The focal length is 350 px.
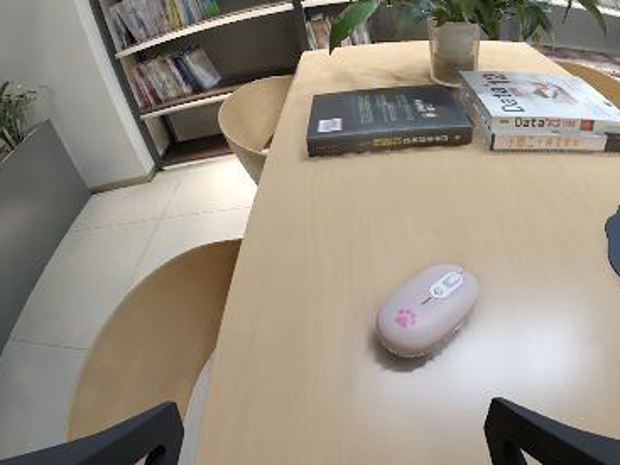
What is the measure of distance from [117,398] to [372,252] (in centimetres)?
34.2

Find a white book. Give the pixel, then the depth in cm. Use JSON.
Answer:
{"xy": [539, 105], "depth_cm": 43.5}

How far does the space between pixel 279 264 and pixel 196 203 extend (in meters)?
1.580

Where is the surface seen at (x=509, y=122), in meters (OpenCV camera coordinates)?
(0.278, -0.157, 0.427)

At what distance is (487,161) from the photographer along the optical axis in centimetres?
44.1

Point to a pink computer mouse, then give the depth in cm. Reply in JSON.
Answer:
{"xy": [445, 310], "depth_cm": 26.6}

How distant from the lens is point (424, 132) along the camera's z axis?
1.540 feet

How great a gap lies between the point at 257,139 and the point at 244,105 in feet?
0.316

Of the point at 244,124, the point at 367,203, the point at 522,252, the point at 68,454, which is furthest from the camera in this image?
the point at 244,124

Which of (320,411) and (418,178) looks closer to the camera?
(320,411)

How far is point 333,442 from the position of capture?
23.2 centimetres

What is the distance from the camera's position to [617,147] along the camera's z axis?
0.403m

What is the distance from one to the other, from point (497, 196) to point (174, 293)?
430 mm

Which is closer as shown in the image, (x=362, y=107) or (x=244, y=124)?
(x=362, y=107)

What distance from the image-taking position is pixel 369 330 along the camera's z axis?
0.298m

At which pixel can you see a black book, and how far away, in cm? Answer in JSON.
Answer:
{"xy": [333, 134], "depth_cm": 49.2}

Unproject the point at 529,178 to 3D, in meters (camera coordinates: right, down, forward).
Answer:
(0.288, -0.073, 0.401)

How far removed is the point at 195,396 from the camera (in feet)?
3.437

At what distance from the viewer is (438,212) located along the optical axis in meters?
0.387

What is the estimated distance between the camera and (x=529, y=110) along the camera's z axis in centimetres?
42.6
